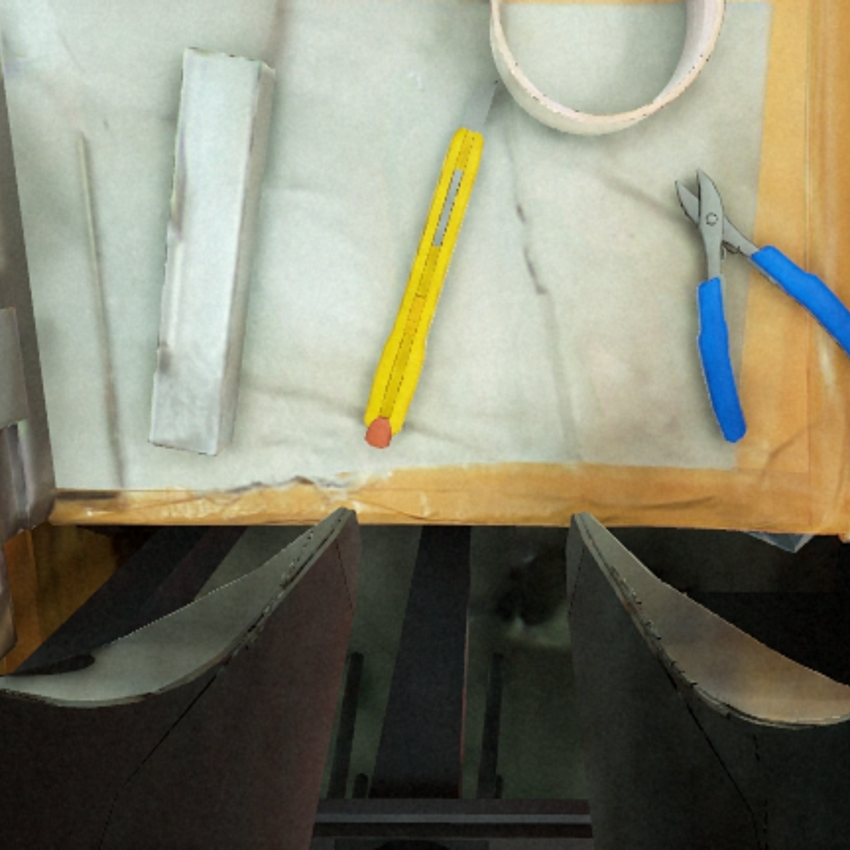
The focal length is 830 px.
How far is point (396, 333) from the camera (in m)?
0.377
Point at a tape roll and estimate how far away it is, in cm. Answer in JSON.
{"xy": [697, 52], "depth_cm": 32.2}
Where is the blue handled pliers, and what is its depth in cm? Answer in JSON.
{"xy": [719, 347], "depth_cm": 37.7}
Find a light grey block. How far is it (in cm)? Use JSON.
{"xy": [225, 134], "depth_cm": 34.3}
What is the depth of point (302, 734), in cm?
11.2
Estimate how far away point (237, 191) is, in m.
0.348
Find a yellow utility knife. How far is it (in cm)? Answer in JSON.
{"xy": [390, 404], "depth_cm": 38.8}
